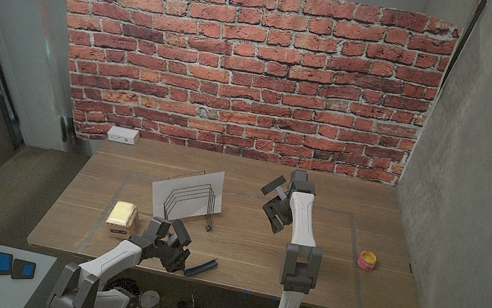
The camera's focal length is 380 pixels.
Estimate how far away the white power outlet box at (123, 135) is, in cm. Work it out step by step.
True size ≈ 15.3 cm
Edge pixels: (107, 132), (138, 138)
Size in pixels = √((138 - 107)² + (138 - 132)²) = 32 px
Distance = focal length · true size / size in pixels = 380 · 15.3 / 32 = 181.7 cm
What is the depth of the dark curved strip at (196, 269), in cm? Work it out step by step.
True size ≈ 13.0 cm
Edge pixels: (183, 274), (216, 262)
Size in pixels = √((216 - 183)² + (274 - 262)²) = 35 px
Distance = focal length · true size / size in pixels = 380 · 13.0 / 35 = 141.1 cm
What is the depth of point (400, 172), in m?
1.852
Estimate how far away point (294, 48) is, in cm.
158.3
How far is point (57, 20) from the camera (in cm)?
244.6
